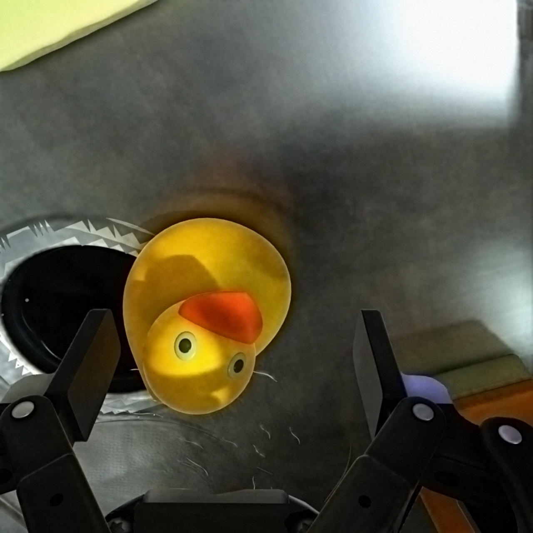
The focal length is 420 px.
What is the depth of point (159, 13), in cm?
12.7
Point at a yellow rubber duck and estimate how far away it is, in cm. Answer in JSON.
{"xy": [213, 307], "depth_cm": 11.9}
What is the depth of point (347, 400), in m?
0.219
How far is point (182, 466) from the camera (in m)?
0.242
